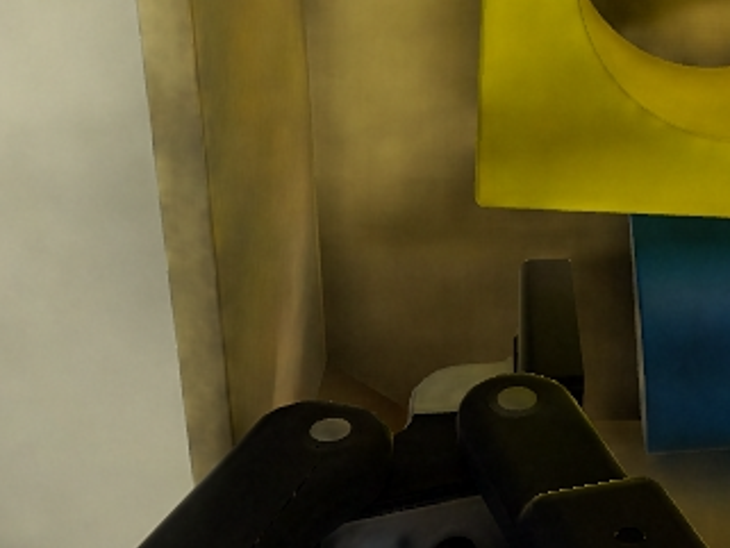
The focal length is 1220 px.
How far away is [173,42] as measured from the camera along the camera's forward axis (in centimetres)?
10.9

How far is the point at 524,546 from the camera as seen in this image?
4.07 inches

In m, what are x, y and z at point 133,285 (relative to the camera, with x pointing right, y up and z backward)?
(-0.035, -0.002, -0.194)

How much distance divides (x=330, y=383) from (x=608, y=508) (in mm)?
93

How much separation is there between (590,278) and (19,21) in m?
0.088

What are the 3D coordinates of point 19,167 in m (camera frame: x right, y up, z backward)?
(-0.050, 0.016, -0.187)

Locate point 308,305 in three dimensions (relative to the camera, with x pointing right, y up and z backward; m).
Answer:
(-0.008, -0.004, -0.173)

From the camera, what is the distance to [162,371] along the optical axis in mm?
200

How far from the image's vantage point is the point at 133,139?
0.599 feet

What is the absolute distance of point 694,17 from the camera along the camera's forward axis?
0.524ft

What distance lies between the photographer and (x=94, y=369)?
0.661 ft

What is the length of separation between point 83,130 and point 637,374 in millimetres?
90

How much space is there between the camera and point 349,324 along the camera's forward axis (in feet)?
0.617

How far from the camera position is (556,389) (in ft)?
0.404

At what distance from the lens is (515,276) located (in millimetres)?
181
